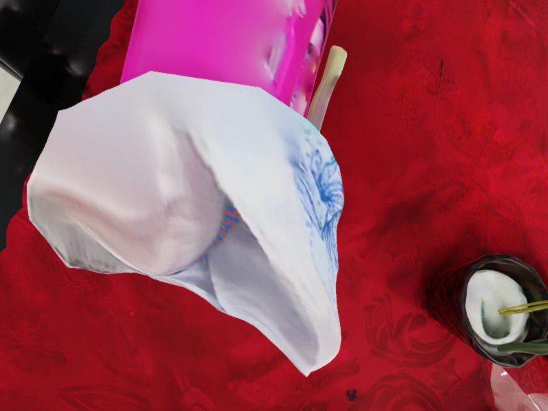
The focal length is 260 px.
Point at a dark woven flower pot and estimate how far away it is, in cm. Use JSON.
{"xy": [509, 294], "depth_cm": 30.4}
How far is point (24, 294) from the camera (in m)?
0.290
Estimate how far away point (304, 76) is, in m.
0.233
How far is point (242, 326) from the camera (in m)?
0.316
